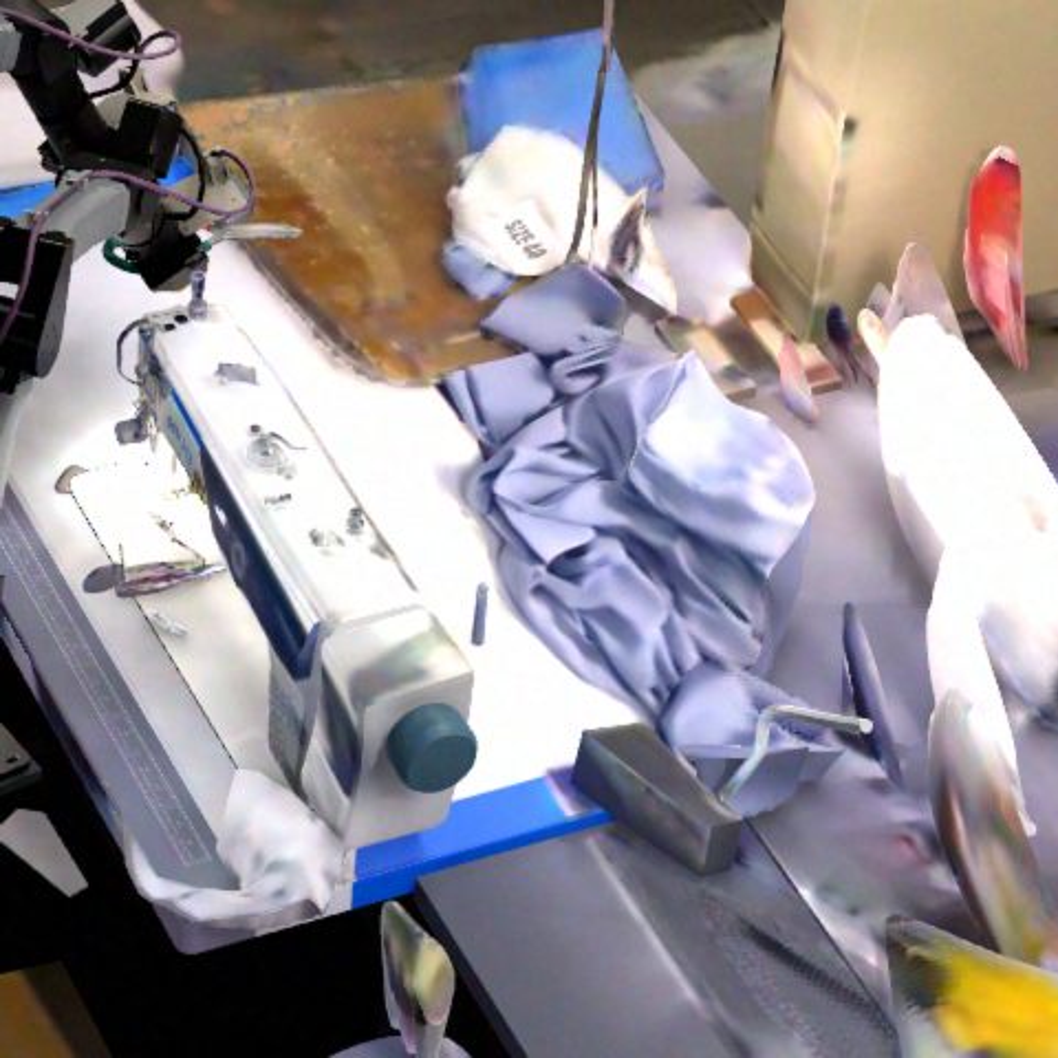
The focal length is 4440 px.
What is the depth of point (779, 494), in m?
4.21
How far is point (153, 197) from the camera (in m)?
4.15
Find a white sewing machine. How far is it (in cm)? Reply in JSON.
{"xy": [296, 602], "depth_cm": 393.5}
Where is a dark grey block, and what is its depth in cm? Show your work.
Position in the image: (657, 816)
Endpoints: (582, 732), (735, 852)
Apparent span = √((735 - 582)² + (852 - 732)²) = 194 px
Actual span ≈ 17.6 cm
Distance = focal length × actual span / apparent span = 4440 × 17.6 / 194 = 402.8 cm
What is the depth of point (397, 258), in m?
4.66
